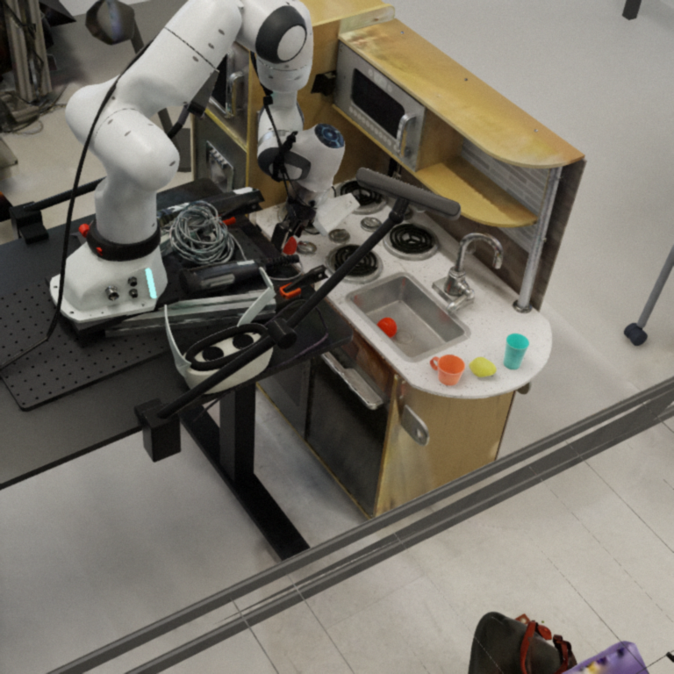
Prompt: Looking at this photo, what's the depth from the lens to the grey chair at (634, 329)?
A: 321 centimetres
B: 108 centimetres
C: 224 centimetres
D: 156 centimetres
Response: A: 321 centimetres

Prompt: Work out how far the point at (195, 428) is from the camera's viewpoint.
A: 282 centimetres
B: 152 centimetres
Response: A: 282 centimetres

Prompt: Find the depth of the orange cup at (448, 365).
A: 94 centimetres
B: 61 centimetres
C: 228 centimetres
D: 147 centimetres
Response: C: 228 centimetres

